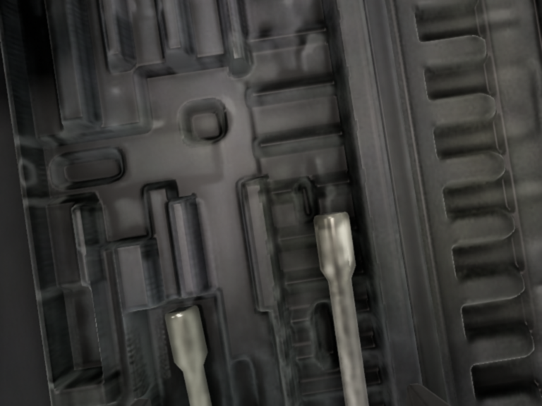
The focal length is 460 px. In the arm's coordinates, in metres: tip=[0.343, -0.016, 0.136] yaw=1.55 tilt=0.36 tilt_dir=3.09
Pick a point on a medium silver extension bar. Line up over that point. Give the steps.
Medium silver extension bar: pixel (341, 238)
Spot straight below the gripper: (275, 357)
Gap right in the picture ≈ 0.021 m
Gap up in the picture ≈ 0.039 m
Picture right, in the arm's axes = (cos(yaw), sin(yaw)) = (cos(1.55), sin(1.55)) = (0.021, 1.000)
Picture up, in the arm's axes = (-sin(yaw), cos(yaw)) = (-1.000, 0.021)
Move = gap right * picture right + gap up * picture up = 0.021 * (0.021, 1.000) + 0.039 * (-1.000, 0.021) = (-0.039, 0.022) m
New position = tip + move = (0.343, -0.016) + (-0.039, 0.022) = (0.304, 0.006) m
Length of the move = sqrt((-0.039)^2 + 0.022^2) = 0.045 m
Lined up before the move (within 0.02 m)? 0.045 >= 0.02, so no
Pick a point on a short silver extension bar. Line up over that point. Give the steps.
Short silver extension bar: pixel (192, 353)
Spot straight below the gripper: (275, 357)
Gap right in the picture ≈ -0.027 m
Gap up in the picture ≈ 0.003 m
Picture right, in the arm's axes = (cos(yaw), sin(yaw)) = (cos(1.55), sin(1.55)) = (0.021, 1.000)
Picture up, in the arm's axes = (-sin(yaw), cos(yaw)) = (-1.000, 0.021)
Move = gap right * picture right + gap up * picture up = -0.027 * (0.021, 1.000) + 0.003 * (-1.000, 0.021) = (-0.004, -0.027) m
New position = tip + move = (0.343, -0.016) + (-0.004, -0.027) = (0.339, -0.043) m
Length of the move = sqrt((-0.004)^2 + (-0.027)^2) = 0.027 m
Lined up before the move (within 0.02 m)? 0.027 >= 0.02, so no
